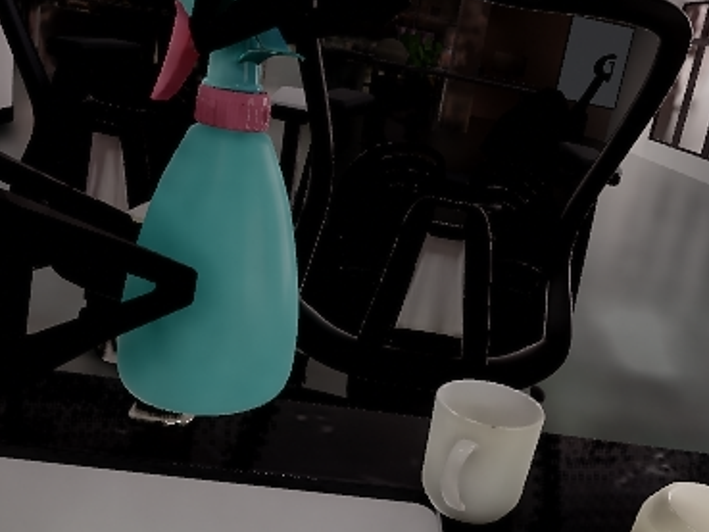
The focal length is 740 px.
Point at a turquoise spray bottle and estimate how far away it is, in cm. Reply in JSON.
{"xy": [243, 285], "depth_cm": 32.1}
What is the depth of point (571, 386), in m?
2.185
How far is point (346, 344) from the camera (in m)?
1.091
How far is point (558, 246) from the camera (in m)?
1.170
